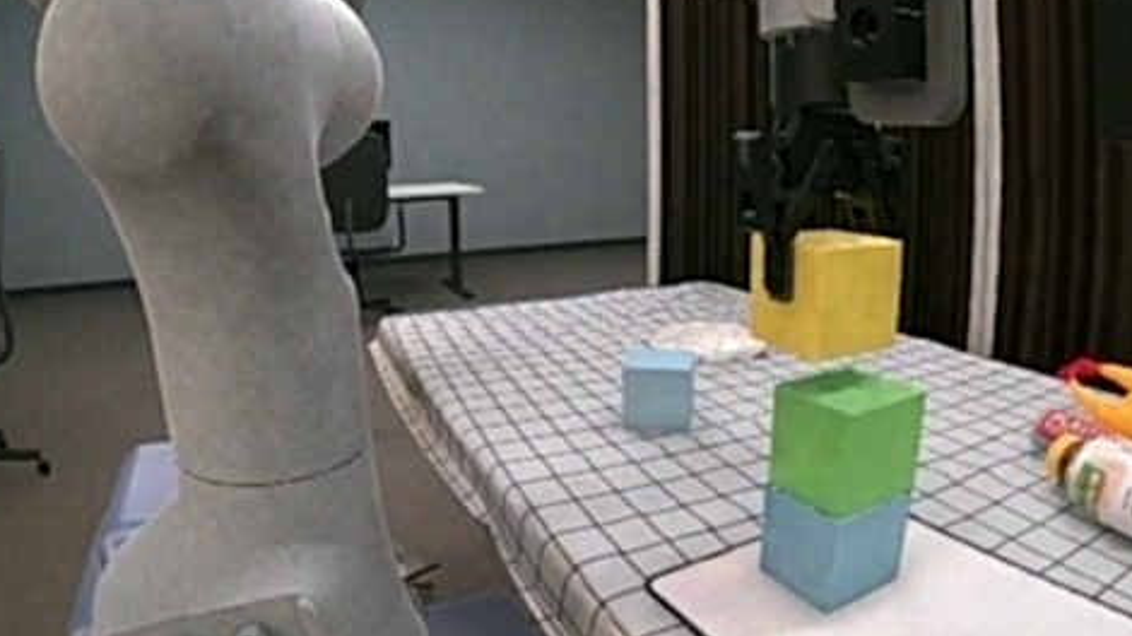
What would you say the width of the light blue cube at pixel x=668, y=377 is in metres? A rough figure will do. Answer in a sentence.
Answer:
A grasp on the light blue cube at pixel x=668, y=377 requires a jaw opening of about 0.07 metres.
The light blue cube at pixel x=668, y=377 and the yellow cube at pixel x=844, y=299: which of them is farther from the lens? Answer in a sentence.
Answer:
Comparing how far the light blue cube at pixel x=668, y=377 and the yellow cube at pixel x=844, y=299 are from the camera, the farther is the light blue cube.
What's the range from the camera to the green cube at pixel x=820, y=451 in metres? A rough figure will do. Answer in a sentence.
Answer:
The depth of the green cube at pixel x=820, y=451 is 0.42 metres.
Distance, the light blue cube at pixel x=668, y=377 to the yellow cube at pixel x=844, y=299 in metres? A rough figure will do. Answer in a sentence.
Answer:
A string stretched from the light blue cube at pixel x=668, y=377 to the yellow cube at pixel x=844, y=299 would measure 0.33 metres.
